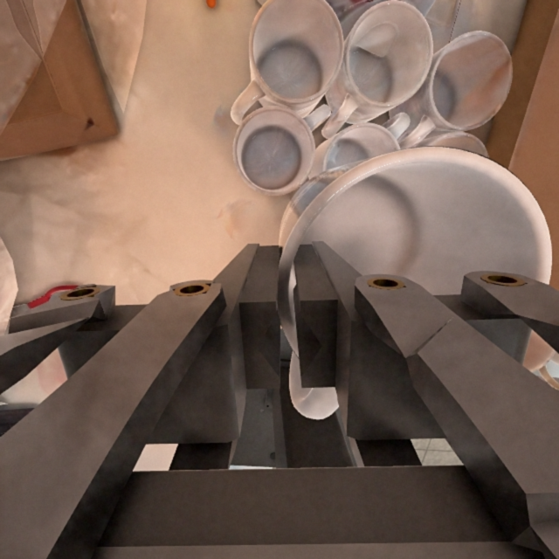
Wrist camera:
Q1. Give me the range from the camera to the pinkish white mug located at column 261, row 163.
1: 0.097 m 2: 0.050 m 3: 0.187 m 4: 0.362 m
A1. 4: 0.362 m

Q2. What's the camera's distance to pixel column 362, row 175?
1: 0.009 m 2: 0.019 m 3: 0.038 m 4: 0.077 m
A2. 4: 0.077 m

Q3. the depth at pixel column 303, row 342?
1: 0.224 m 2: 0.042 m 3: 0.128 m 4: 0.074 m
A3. 4: 0.074 m

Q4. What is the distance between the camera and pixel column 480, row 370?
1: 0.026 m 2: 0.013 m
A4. 1: 0.026 m

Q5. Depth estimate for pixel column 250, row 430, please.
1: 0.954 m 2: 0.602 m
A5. 1: 0.954 m

